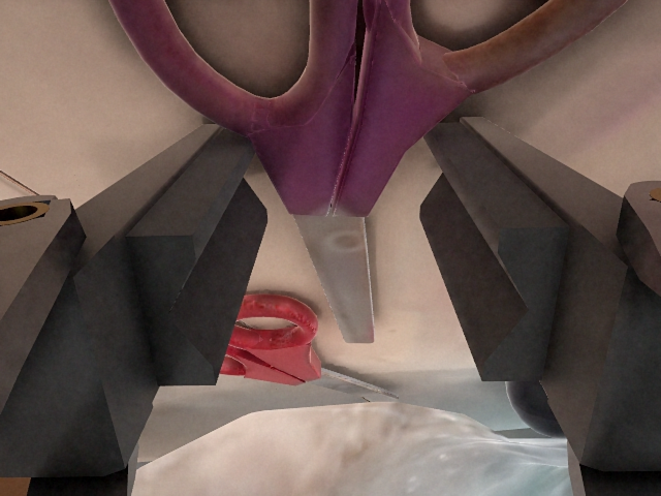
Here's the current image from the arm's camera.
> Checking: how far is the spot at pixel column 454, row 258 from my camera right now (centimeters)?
8.5 centimeters or so.
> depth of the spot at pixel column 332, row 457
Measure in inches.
Roughly 9.4 inches.
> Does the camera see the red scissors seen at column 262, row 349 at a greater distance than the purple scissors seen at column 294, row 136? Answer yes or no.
Yes.
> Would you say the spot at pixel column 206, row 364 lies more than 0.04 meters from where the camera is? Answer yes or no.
Yes.
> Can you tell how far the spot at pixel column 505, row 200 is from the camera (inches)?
Close to 2.5 inches.
